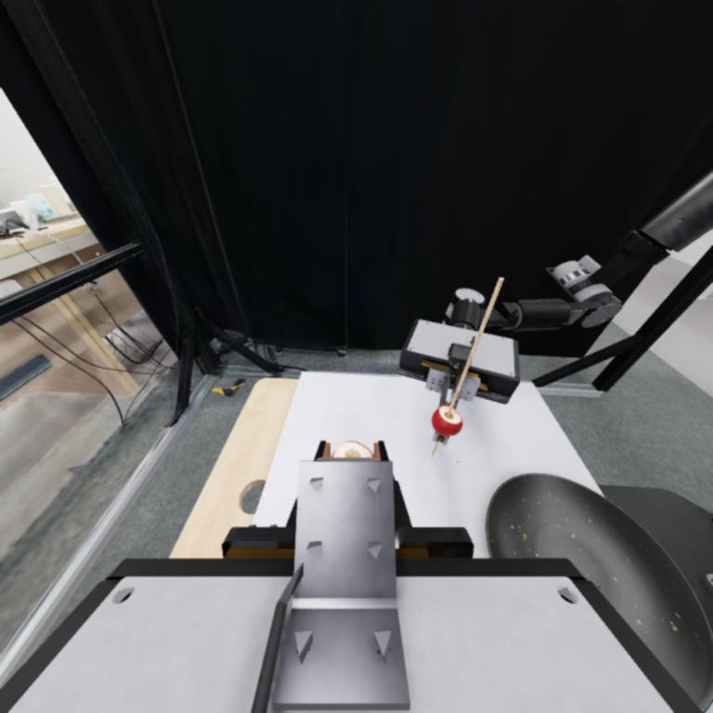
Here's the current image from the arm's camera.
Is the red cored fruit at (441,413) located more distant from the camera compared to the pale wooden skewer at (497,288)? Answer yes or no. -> yes
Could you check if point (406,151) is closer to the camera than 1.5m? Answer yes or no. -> yes
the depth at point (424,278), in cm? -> roughly 129.2cm
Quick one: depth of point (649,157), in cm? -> roughly 93.4cm
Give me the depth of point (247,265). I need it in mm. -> roughly 1243mm
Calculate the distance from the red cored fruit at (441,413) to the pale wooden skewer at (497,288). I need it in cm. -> roughly 13.5cm
